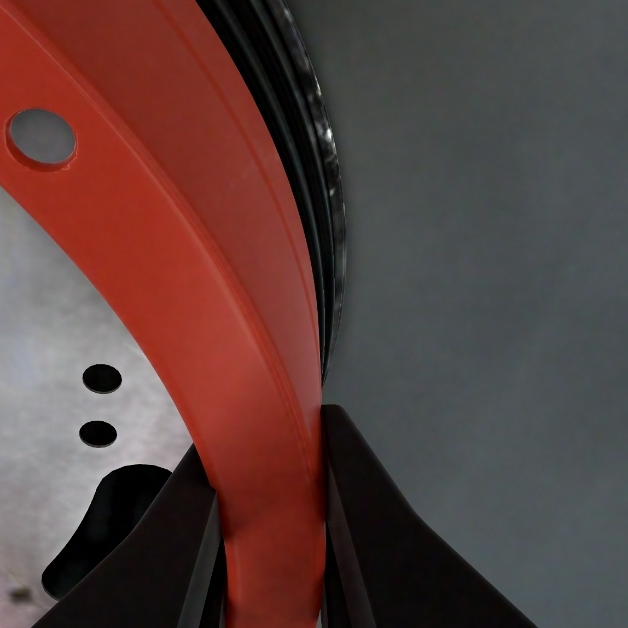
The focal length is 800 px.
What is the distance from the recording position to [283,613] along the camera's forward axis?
10.6 centimetres

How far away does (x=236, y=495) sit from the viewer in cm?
9.2

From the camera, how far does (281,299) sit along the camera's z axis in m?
0.09

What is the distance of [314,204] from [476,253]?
4.6 centimetres

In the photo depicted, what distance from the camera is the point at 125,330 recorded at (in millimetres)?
129

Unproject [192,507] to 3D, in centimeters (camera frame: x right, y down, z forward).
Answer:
(-1.3, 2.1, 8.7)

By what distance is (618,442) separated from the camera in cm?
20.4

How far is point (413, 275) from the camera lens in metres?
0.17

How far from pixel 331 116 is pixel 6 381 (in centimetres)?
7.4

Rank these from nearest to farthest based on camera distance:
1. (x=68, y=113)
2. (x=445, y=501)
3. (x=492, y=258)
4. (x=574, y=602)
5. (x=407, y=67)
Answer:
(x=68, y=113) < (x=407, y=67) < (x=492, y=258) < (x=445, y=501) < (x=574, y=602)

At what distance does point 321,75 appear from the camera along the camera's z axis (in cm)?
14.2

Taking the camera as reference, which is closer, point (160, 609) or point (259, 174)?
point (160, 609)

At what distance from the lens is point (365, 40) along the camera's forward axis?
13.9cm

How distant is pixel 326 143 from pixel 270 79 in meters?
0.03

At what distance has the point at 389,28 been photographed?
138 mm

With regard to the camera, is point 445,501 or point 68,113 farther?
point 445,501

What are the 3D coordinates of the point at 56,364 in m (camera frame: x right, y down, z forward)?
(-0.043, 0.008, 0.131)

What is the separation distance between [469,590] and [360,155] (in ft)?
0.32

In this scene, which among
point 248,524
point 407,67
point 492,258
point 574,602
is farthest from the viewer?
point 574,602

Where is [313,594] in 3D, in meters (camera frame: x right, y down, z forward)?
(0.000, 0.037, 0.105)

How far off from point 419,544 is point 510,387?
12.0cm

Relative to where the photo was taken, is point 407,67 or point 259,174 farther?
point 407,67

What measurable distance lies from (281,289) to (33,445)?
0.07 meters
